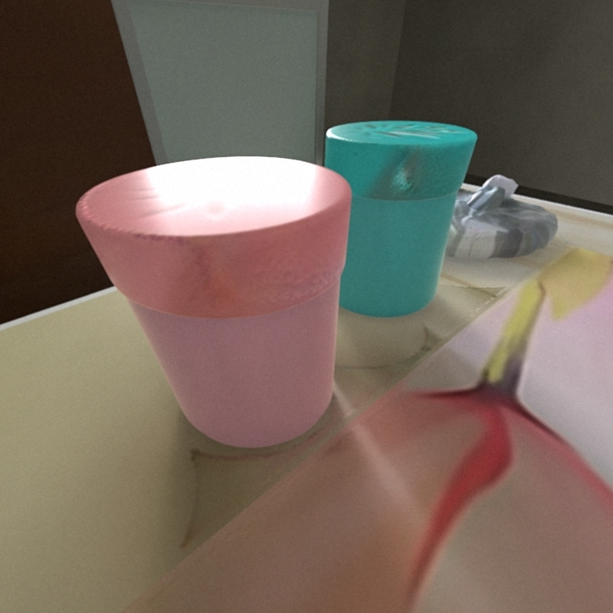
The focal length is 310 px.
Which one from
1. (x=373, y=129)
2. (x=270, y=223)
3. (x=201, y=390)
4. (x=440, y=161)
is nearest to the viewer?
(x=270, y=223)

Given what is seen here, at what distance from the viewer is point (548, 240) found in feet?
0.733

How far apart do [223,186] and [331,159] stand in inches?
3.00

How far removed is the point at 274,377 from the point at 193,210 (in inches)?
1.72

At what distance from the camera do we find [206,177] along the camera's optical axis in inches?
3.33

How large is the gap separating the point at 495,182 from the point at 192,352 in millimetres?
280

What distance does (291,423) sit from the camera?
96mm

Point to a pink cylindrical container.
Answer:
(292,368)

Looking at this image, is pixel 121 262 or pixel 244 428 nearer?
pixel 121 262

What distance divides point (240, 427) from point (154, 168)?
3.16 inches

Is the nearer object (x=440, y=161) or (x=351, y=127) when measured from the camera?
(x=440, y=161)

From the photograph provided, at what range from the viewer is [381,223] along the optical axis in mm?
137

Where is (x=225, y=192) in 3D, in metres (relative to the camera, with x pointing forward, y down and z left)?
(0.074, -0.025, 0.019)

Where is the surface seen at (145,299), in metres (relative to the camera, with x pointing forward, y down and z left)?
(0.066, -0.001, 0.035)

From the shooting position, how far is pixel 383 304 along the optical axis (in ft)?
0.519

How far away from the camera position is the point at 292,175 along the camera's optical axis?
8.7cm

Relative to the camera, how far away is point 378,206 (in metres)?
0.134

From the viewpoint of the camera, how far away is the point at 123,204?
6.8 centimetres
